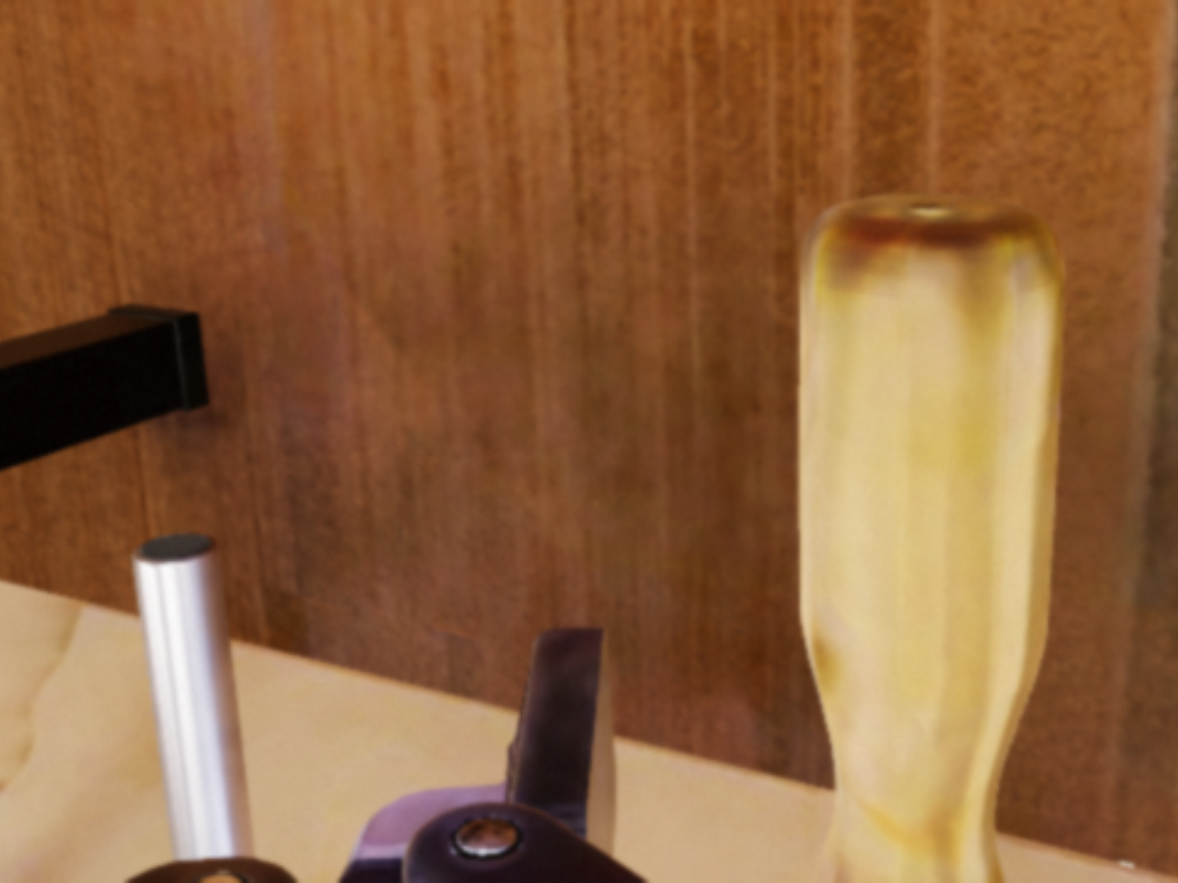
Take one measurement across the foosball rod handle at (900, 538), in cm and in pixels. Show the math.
True size ≈ 3.5 cm
Edges: (800, 538), (1052, 538)
Size in pixels = 1052 - 800 = 252 px
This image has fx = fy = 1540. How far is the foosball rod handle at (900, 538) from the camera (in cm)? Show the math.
Depth = focal length * true size / size in pixels = 1540 * 3.5 / 252 = 21.4 cm
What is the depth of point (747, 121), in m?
1.103
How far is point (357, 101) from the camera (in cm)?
126.0
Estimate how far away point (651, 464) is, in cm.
122.5
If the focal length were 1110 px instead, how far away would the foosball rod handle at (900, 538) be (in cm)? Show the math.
Depth = focal length * true size / size in pixels = 1110 * 3.5 / 252 = 15.4 cm
